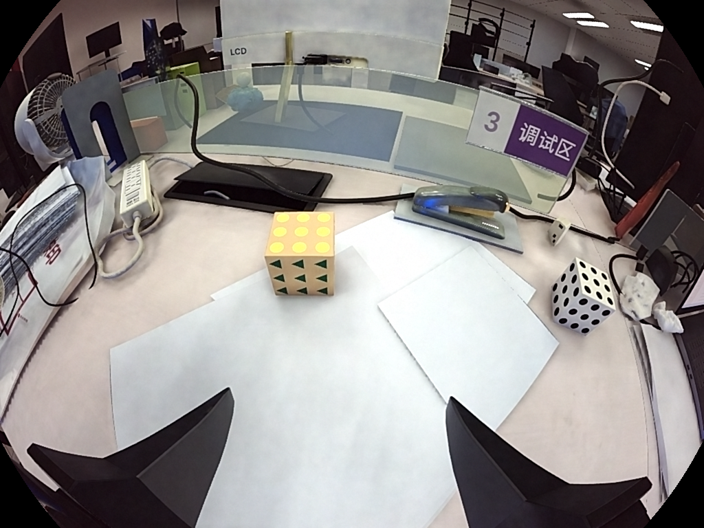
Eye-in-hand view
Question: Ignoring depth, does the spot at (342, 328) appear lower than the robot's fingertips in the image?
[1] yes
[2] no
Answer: 2

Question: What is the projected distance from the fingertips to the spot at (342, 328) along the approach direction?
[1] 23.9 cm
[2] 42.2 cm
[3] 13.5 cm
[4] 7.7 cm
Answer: 3

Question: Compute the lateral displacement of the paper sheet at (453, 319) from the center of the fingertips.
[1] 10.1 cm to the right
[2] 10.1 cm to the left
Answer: 1

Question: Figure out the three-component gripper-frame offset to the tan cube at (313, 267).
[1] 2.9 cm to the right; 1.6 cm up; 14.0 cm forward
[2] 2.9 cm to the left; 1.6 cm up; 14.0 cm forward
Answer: 2

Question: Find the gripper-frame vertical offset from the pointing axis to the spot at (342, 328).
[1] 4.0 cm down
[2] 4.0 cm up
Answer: 1

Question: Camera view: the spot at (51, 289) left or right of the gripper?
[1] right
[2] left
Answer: 2

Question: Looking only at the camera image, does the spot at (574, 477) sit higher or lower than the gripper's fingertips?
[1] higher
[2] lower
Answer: 2

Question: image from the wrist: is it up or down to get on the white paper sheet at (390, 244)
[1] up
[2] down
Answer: 1

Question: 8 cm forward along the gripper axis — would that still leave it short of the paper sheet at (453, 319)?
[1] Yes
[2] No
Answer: 1

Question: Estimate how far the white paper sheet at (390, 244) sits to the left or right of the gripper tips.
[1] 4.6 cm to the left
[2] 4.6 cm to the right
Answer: 2

